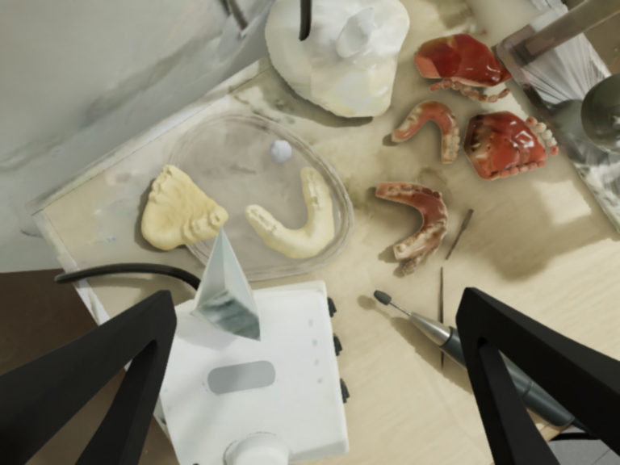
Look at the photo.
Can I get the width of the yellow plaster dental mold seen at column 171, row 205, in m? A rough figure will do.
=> 0.05 m
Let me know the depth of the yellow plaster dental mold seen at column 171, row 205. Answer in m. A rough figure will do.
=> 0.28 m
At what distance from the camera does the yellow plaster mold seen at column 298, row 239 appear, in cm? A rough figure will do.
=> 27 cm
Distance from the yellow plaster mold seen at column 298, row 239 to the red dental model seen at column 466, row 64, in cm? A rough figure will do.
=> 18 cm
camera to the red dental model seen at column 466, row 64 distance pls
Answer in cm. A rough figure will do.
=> 27 cm
